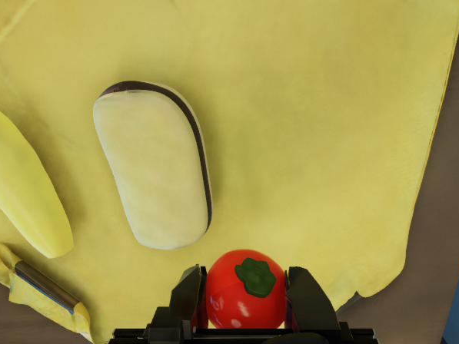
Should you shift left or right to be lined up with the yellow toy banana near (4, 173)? Left.
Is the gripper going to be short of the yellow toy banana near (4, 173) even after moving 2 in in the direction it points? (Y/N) N.
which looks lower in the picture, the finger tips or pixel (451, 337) Pixel (451, 337).
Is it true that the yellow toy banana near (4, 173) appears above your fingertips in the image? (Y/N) Y.
